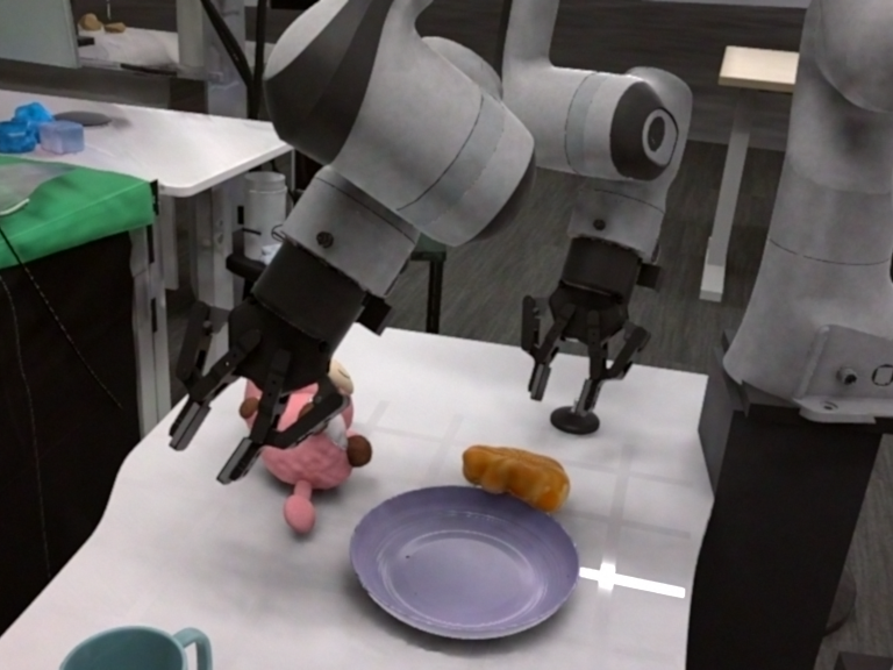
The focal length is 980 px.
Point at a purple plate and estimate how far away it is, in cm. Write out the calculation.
Pixel: (462, 581)
Edges: (351, 561), (579, 561)
Span in the image = 579 - 351 = 228 px
Physical span ≈ 19.5 cm
Depth = focal length · physical span / span in the image = 980 · 19.5 / 228 = 83.8 cm
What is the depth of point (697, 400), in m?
1.166
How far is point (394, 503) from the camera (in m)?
0.897
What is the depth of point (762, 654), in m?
1.047
